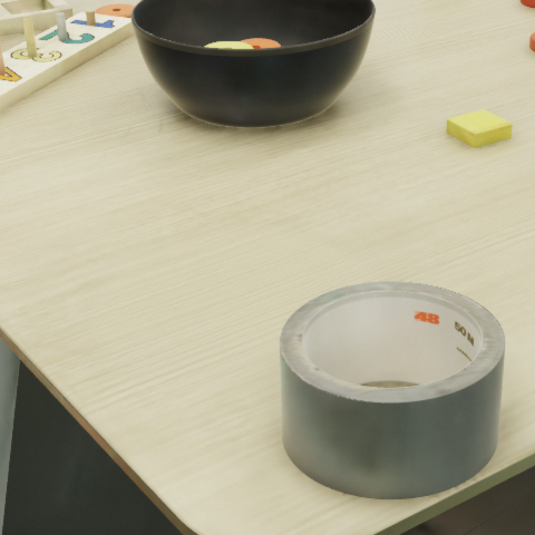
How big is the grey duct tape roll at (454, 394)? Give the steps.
True size ≈ 9.0 cm
Opposite edges: (280, 390), (501, 390)
Size in pixels = 501 - 280 = 221 px
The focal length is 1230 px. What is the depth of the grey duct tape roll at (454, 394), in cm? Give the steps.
Distance from the camera = focal length * true size / size in pixels = 1230 * 9.0 / 221 = 50.1 cm
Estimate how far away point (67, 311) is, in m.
0.637
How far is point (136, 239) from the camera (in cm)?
70.6
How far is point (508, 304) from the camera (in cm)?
63.4
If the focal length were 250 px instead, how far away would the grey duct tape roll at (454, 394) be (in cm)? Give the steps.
Distance from the camera = focal length * true size / size in pixels = 250 * 9.0 / 221 = 10.2 cm
